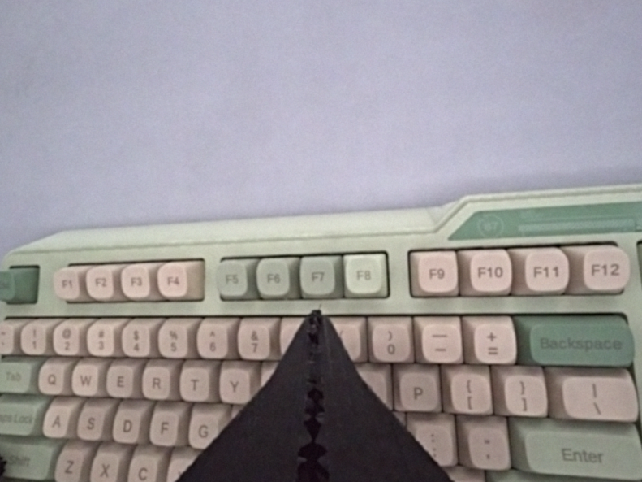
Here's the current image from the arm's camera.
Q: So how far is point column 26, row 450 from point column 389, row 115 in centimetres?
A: 25.0 centimetres
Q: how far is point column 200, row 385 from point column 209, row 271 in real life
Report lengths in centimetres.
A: 5.0 centimetres
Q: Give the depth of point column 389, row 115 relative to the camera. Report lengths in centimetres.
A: 18.9 centimetres
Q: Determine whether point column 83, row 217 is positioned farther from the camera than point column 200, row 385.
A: yep
